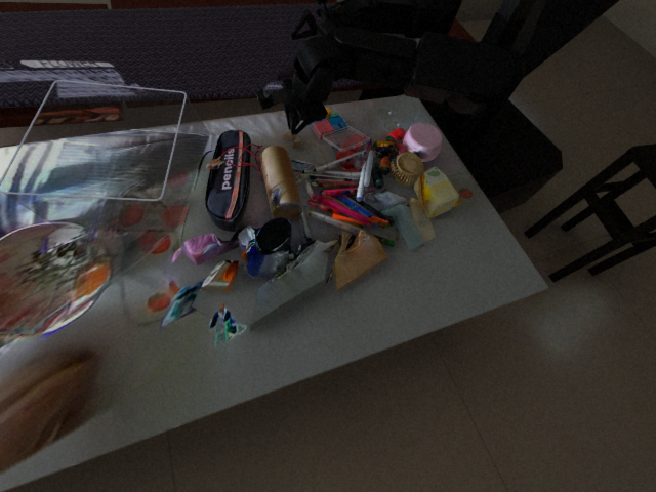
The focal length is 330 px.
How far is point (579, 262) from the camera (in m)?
1.133
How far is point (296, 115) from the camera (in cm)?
69.2
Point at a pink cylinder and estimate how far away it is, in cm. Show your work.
Position in the image: (421, 145)
Edges: (407, 131), (439, 151)
Apparent span = √((439 − 407)² + (151 − 131)²) = 38 px
True span ≈ 9.4 cm
Distance = focal length × true span / apparent span = 330 × 9.4 / 38 = 81.6 cm
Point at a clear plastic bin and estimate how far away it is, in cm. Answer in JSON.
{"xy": [126, 150], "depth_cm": 74.5}
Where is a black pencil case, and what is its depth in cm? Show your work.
Position in the image: (220, 191)
Edges: (209, 176), (251, 183)
Apparent span = √((251 − 209)² + (183 − 176)²) = 43 px
True span ≈ 9.1 cm
Distance = focal length × true span / apparent span = 330 × 9.1 / 43 = 69.8 cm
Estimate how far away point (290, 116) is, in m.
0.702
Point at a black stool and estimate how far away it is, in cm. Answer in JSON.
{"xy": [615, 227], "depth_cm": 101.6}
